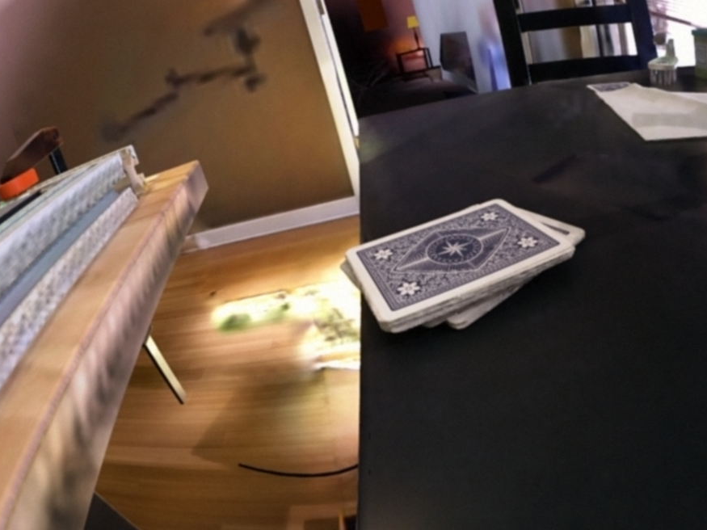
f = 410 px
Relative to the camera, the brush at x=662, y=66 sits at a depth of 375 millimetres.
In camera coordinates, the chair at x=543, y=72 has a depth of 860 millimetres.
Between pixel x=672, y=184 and the white paper sheet at x=678, y=113, the one that comes first in depth is pixel x=672, y=184.
As for pixel x=603, y=471 and pixel x=613, y=359, the farther away is pixel x=613, y=359.
Given pixel x=556, y=122 and pixel x=469, y=392, the farther one from the lens is pixel x=556, y=122.
From where the picture was taken, pixel x=572, y=25 is about 792 millimetres away.
In camera coordinates, pixel x=545, y=265 has a depth of 157 millimetres.
